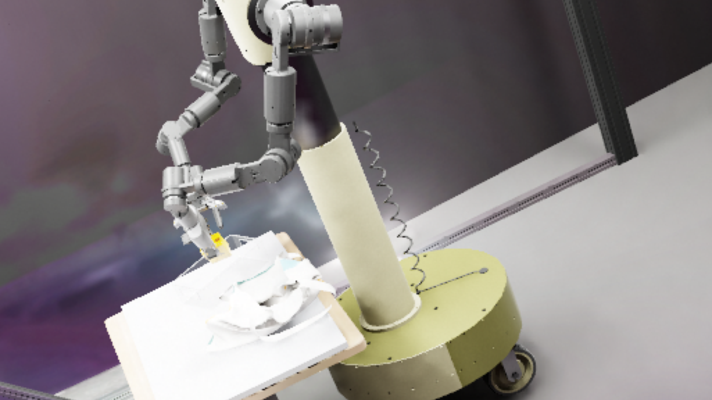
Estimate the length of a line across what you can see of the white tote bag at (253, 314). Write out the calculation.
True span ≈ 35.7 cm
Edges: (207, 345), (319, 273)
Span in pixels = √((319 - 207)² + (345 - 273)²) = 133 px
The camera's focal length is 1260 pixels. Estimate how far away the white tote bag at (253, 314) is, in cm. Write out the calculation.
Distance from the camera = focal length · true span / span in pixels = 1260 · 35.7 / 133 = 338.2 cm
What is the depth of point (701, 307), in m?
3.73
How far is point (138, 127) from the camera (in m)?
4.57
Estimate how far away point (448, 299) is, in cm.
367.7
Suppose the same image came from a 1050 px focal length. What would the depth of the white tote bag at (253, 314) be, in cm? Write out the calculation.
Distance from the camera = focal length · true span / span in pixels = 1050 · 35.7 / 133 = 281.8 cm
